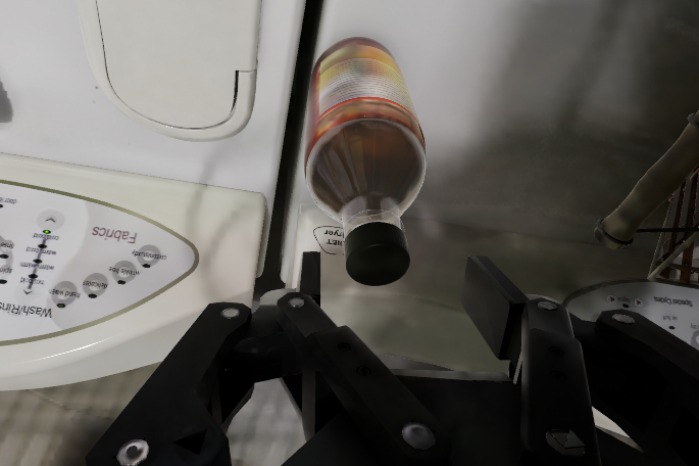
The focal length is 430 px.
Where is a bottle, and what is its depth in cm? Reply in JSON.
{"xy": [348, 176], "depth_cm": 21.2}
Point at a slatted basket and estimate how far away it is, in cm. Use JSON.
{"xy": [653, 187], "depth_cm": 25.4}
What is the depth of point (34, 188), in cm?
36.0
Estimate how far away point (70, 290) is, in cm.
34.0
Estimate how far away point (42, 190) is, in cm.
36.1
